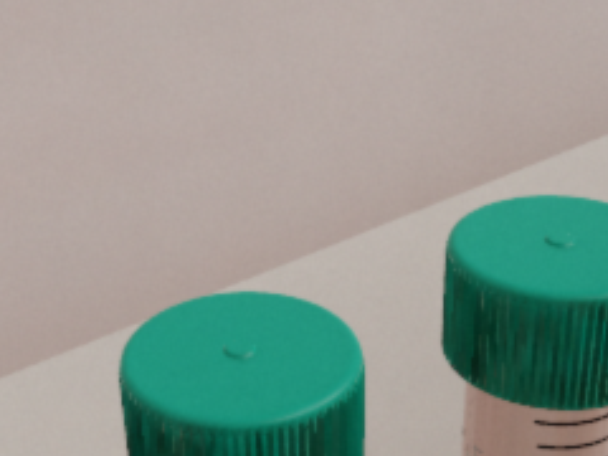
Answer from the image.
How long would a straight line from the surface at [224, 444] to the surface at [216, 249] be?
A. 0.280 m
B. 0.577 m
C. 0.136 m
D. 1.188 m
A
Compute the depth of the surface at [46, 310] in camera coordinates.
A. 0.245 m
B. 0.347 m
B
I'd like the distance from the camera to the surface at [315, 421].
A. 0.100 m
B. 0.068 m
A
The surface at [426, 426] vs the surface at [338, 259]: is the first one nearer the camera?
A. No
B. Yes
B
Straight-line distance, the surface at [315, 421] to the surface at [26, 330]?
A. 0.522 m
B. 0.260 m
B
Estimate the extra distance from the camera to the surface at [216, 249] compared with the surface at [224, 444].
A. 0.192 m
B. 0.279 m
B
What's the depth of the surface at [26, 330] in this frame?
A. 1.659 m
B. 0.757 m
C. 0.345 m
C
